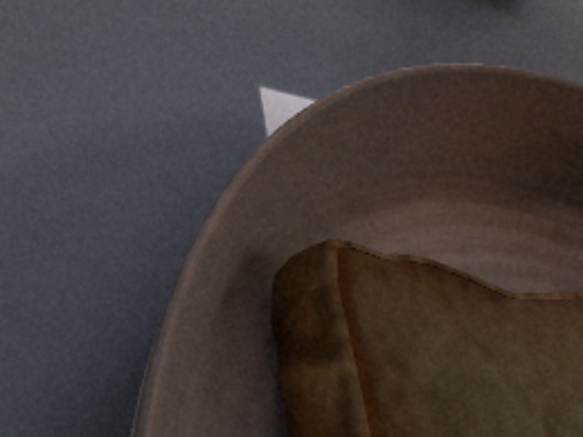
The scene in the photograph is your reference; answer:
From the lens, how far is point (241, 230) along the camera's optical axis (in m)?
0.108

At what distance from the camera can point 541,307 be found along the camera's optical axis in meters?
0.129

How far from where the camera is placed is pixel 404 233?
0.499 feet

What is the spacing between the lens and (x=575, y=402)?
118 millimetres

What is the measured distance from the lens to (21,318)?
0.103m

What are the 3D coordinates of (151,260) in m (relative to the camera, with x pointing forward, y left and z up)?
(0.128, 0.032, -0.009)

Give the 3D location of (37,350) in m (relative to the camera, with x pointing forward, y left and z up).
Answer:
(0.102, 0.048, -0.025)

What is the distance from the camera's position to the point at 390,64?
226 mm

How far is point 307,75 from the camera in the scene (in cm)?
19.9

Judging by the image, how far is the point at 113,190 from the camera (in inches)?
5.26

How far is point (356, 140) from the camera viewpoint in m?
0.138

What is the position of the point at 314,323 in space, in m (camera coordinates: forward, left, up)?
(0.102, -0.002, -0.018)
